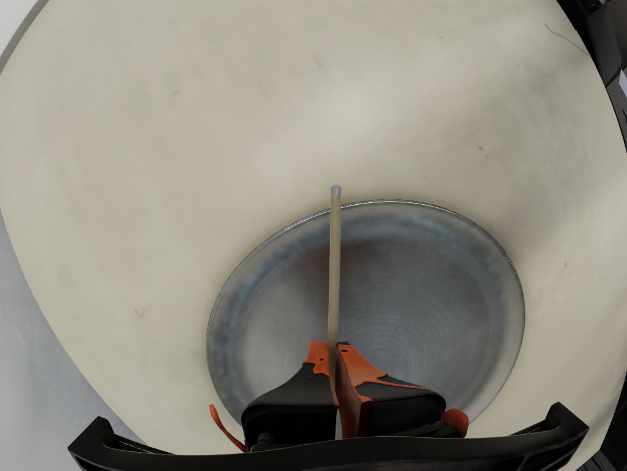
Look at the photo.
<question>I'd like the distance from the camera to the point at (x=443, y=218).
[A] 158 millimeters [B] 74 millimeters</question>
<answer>[A]</answer>
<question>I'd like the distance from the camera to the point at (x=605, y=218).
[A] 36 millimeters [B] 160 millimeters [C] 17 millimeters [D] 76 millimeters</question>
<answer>[B]</answer>
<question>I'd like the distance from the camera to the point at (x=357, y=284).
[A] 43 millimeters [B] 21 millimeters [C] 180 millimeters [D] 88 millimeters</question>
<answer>[C]</answer>
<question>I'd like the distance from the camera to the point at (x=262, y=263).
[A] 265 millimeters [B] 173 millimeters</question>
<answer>[B]</answer>
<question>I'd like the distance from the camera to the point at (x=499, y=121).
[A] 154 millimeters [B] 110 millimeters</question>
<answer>[A]</answer>
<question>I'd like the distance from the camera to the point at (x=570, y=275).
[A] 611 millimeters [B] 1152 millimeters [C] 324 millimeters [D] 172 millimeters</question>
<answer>[D]</answer>
